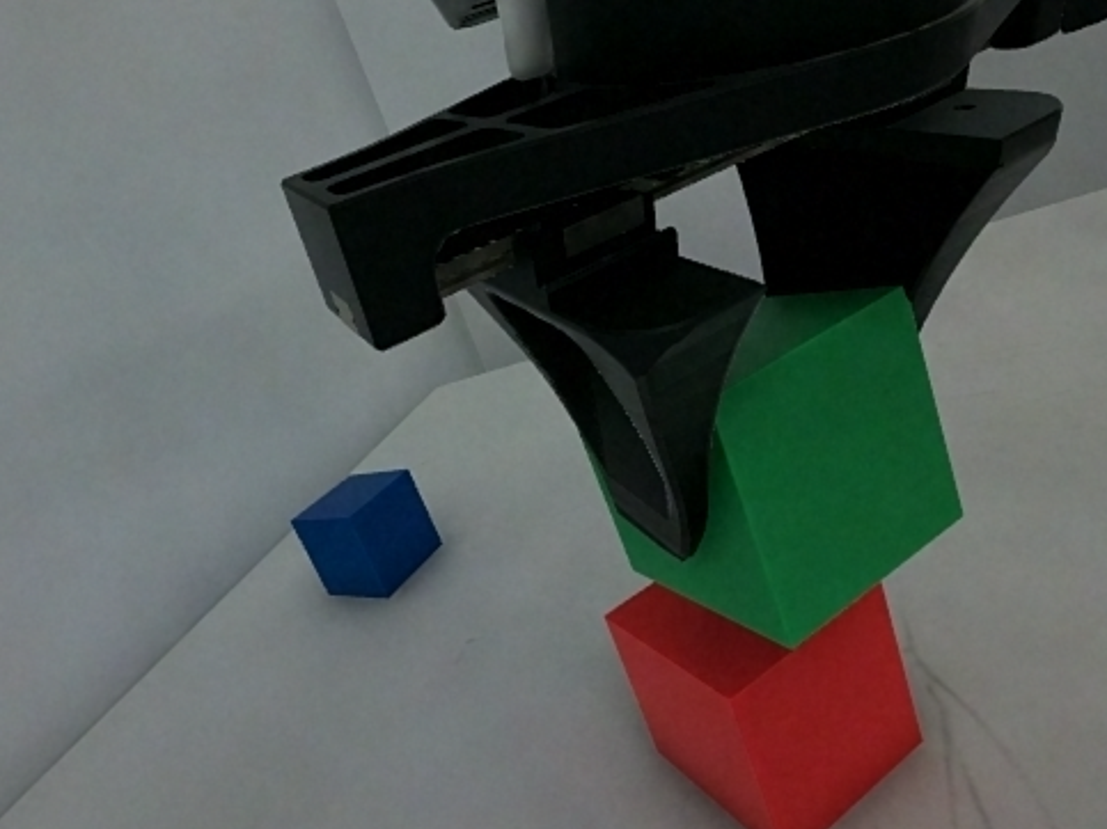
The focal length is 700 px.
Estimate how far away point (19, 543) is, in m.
0.350
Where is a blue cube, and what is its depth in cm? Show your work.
Position in the image: (388, 509)
Edge pixels: (312, 565), (425, 508)
Apparent size = √((425 − 312)² + (565 − 508)²) = 127 px
Actual size ≈ 7.0 cm
Depth = focal length × actual size ÷ apparent size = 700 × 7.0 ÷ 127 = 38.6 cm
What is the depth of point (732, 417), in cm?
11.6
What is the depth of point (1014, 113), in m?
0.112
